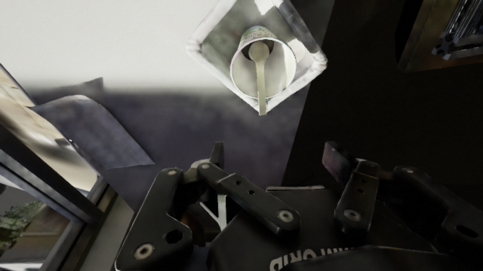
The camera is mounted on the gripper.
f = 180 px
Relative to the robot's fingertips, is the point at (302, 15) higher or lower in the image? Higher.
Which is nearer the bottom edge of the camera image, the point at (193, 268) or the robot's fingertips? The point at (193, 268).
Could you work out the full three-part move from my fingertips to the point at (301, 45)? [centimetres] 8.6 centimeters to the right / 10.2 centimeters up / 21.3 centimeters forward.
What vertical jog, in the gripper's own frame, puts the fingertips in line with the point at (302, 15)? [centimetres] 15.0 centimeters up.
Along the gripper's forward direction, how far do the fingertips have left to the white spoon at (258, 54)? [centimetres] Around 20.0 centimeters.
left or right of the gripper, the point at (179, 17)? Left.
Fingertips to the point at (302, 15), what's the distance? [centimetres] Around 28.0 centimeters.
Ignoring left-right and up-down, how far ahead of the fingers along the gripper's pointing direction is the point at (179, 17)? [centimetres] Around 22.6 centimeters.
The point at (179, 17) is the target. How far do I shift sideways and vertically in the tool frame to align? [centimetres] 13.0 centimeters to the left / 14.7 centimeters up.
